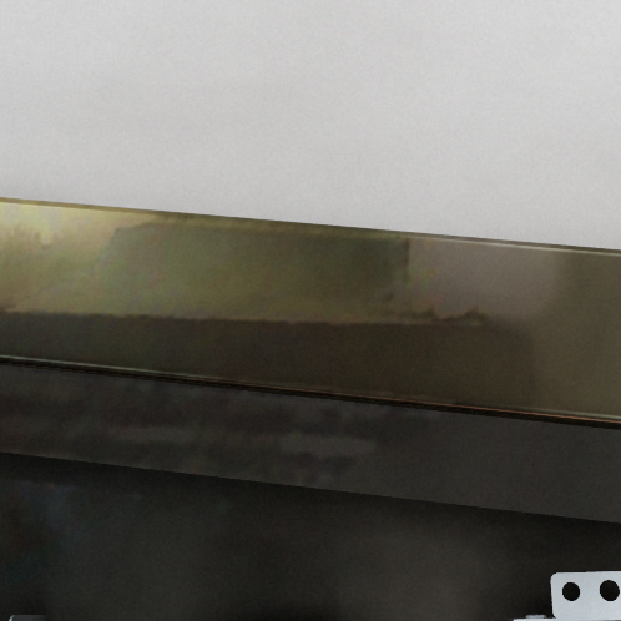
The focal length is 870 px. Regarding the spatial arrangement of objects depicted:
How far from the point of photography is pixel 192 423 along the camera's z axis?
0.20 m

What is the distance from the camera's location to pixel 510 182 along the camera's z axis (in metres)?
0.26

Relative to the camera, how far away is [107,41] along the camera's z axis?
0.30 meters

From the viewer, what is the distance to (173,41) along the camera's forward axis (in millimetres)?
296

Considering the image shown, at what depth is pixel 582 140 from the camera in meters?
0.26

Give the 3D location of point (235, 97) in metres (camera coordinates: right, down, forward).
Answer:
(-0.024, -0.069, 0.286)

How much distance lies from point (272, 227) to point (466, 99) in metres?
0.10

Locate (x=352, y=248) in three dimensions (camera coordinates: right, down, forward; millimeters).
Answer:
(10, -15, 210)

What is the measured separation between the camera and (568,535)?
0.614 feet

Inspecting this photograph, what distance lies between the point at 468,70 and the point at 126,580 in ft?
0.60

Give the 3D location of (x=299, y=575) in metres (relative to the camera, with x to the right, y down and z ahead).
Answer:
(-0.002, 0.058, 0.195)

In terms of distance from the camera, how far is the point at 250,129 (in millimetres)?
282

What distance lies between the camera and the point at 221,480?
20.6cm

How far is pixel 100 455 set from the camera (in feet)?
0.66
